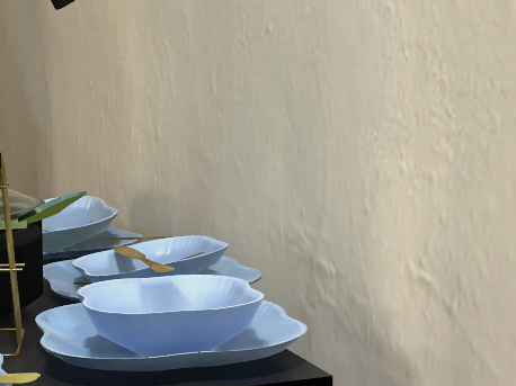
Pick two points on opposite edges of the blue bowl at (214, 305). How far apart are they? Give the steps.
True size ≈ 15.4 cm
Edges: (91, 320), (257, 309)
Size in the image = sqrt((257 - 91)^2 + (320 - 309)^2) = 166 px
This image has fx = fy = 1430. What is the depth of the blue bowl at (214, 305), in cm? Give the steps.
Distance = focal length * true size / size in the image = 1430 * 15.4 / 166 = 132.7 cm
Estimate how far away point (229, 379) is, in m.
1.282
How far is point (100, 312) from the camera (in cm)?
130.0
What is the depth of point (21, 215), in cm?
149.3
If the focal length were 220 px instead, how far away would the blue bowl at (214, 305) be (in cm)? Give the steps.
Distance = focal length * true size / size in the image = 220 * 15.4 / 166 = 20.4 cm
